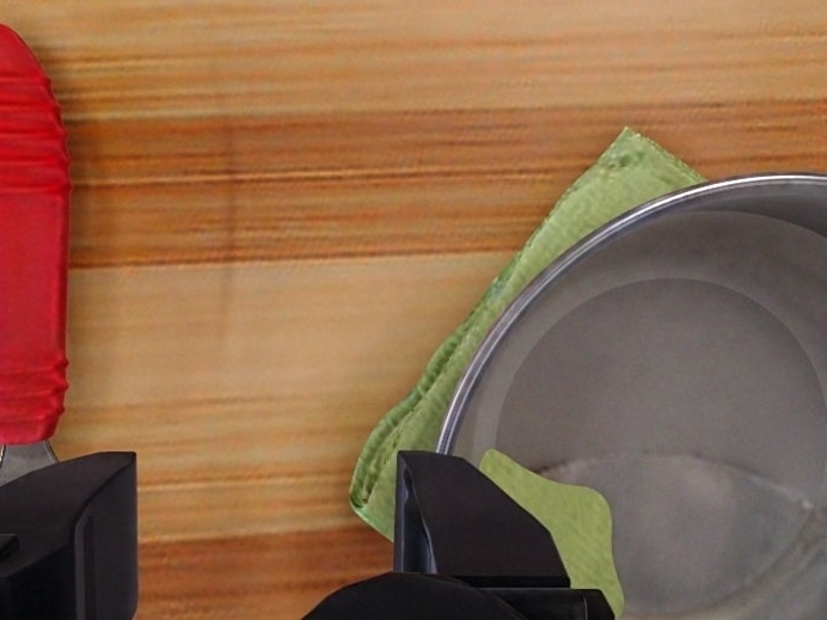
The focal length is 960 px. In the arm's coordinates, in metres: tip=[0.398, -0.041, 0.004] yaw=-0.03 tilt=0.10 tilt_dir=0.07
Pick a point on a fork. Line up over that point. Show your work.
Fork: pixel (17, 201)
Where the gripper would land: (272, 412)
Offset right in the image ≈ -0.049 m
Offset up in the image ≈ 0.047 m
Image right, in the arm's axes = (cos(yaw), sin(yaw)) = (cos(-0.03), sin(-0.03)) = (1.000, -0.030)
Image up, in the arm's axes = (-sin(yaw), cos(yaw)) = (0.030, 1.000)
Move = offset right * image right + offset up * image up = -0.049 * (1.000, -0.030) + 0.047 * (0.030, 1.000) = (-0.048, 0.048) m
Goal = tip + move = (0.398, -0.041) + (-0.048, 0.048) = (0.350, 0.007) m
Length of the move = sqrt((-0.048)^2 + 0.048^2) = 0.068 m
Lined up before moving (within 0.02 m)? 0.068 >= 0.02, so no
